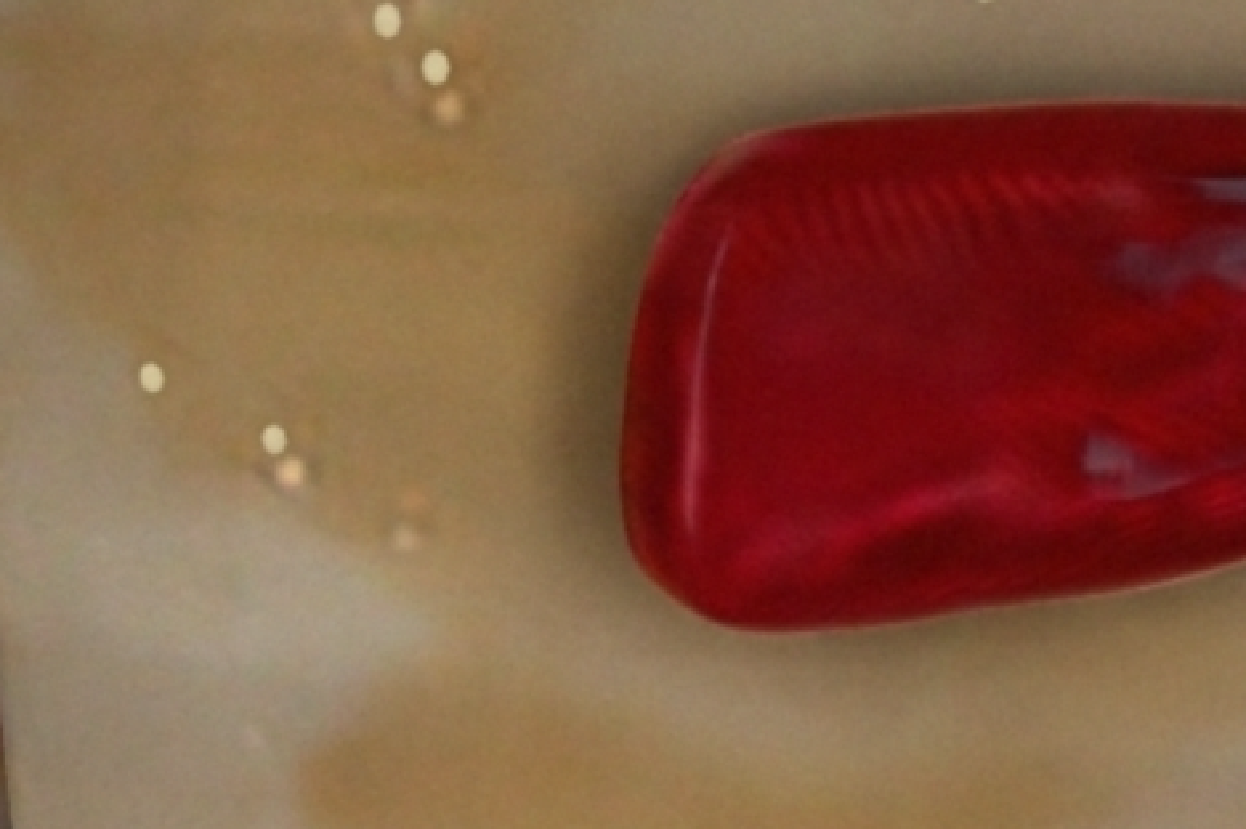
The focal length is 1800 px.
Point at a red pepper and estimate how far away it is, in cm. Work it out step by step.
Position in the image: (1119, 421)
Edge pixels: (1010, 104), (1043, 602)
Size in the image = sqrt((1043 - 1010)**2 + (602 - 104)**2) = 499 px
True size ~ 5.3 cm
Depth = focal length * true size / size in the image = 1800 * 5.3 / 499 = 19.1 cm
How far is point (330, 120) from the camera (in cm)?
21.2
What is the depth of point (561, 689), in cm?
23.3
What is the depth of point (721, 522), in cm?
19.7
